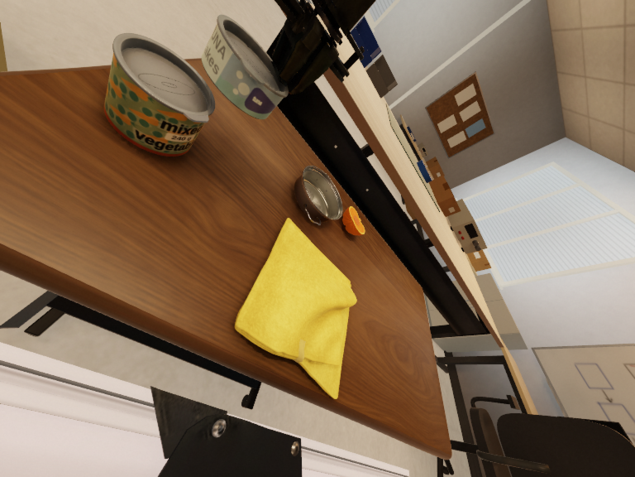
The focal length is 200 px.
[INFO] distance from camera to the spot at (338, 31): 158 mm
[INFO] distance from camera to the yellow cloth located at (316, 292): 247 mm
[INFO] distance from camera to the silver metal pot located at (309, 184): 360 mm
